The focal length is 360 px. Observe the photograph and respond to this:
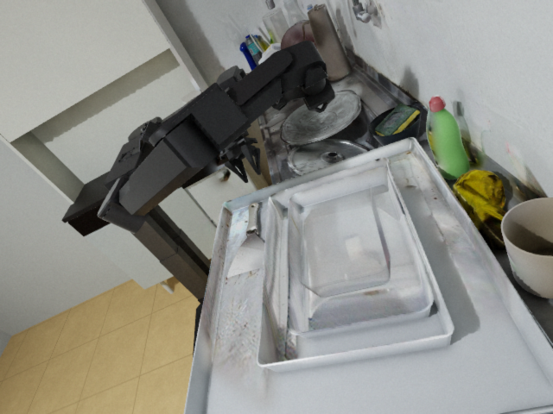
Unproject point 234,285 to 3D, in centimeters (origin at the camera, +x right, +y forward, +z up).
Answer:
(-9.7, 83.3, -18.2)

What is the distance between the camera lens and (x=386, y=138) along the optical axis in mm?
976

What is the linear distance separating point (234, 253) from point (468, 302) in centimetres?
53.8

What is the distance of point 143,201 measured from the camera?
81.5cm

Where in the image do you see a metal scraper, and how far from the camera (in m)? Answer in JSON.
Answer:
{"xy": [254, 261], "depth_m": 0.857}

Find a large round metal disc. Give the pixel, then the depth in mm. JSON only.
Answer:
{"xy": [295, 126], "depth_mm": 1415}

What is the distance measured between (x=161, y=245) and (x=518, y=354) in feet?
3.401

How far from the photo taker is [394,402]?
522mm

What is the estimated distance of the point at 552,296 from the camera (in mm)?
552

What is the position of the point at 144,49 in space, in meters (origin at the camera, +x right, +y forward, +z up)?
(-0.601, 1.634, 0.719)

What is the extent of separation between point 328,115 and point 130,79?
1141mm

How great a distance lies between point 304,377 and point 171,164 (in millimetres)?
445

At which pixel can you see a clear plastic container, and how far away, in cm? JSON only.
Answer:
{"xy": [344, 225], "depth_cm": 81.9}

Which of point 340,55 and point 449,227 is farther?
point 340,55

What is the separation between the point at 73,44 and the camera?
158.7 cm

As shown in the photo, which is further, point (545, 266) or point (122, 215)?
point (122, 215)

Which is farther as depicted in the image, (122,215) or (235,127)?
(122,215)

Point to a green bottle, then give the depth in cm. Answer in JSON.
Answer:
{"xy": [447, 133], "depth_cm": 75.6}

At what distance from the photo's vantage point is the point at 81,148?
2.070 m

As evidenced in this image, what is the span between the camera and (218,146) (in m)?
0.688

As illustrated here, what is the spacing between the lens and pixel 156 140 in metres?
0.659
